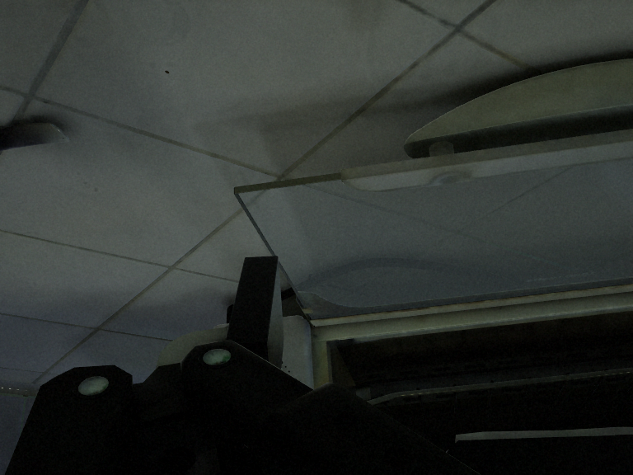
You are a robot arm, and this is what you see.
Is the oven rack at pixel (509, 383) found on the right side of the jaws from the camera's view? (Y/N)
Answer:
Y
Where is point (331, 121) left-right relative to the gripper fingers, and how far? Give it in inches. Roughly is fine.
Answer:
Roughly 1 inch to the left.
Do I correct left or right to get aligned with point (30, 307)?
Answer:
I'd say left.
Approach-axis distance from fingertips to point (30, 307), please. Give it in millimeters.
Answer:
236 millimeters along the approach axis.
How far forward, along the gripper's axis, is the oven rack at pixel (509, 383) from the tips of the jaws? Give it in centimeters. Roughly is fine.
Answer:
About 18 centimeters.
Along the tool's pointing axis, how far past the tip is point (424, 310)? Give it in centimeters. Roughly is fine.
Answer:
Point (424, 310): 20 centimeters.
